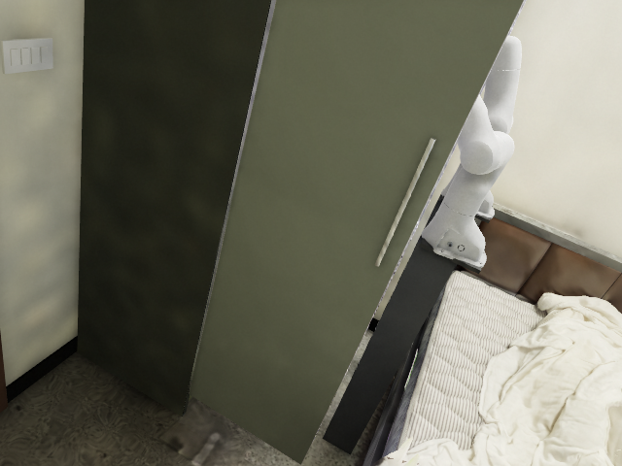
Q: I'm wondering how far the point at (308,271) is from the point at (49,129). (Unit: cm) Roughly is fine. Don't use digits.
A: Ninety-two centimetres
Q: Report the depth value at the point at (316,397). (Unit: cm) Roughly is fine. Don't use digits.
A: One hundred sixty-two centimetres
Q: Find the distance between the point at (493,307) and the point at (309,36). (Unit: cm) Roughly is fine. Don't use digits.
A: One hundred fifty-three centimetres
